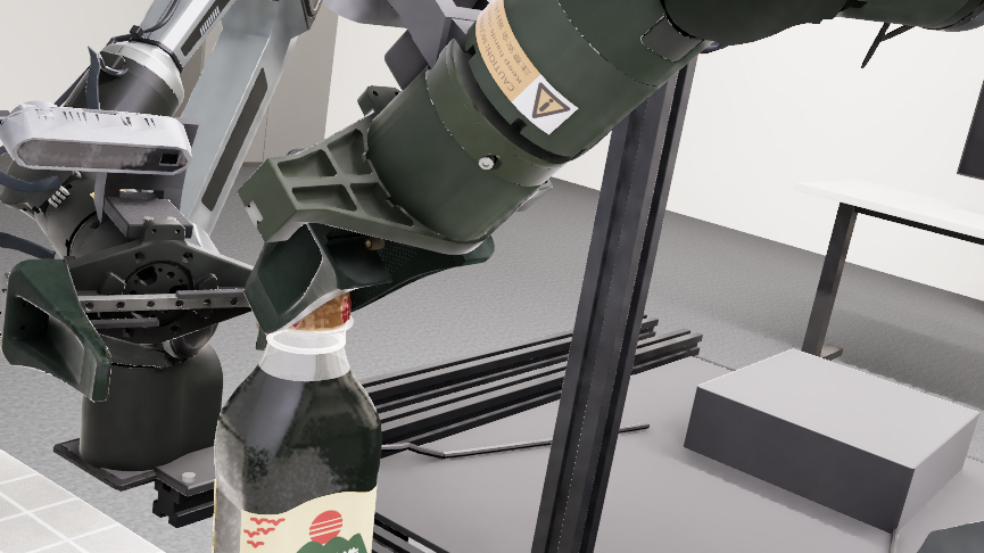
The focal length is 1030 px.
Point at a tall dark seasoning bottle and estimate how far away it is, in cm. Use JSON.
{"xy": [289, 552], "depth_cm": 42.6}
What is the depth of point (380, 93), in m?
0.379
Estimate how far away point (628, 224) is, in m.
0.594
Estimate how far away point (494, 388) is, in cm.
106.9
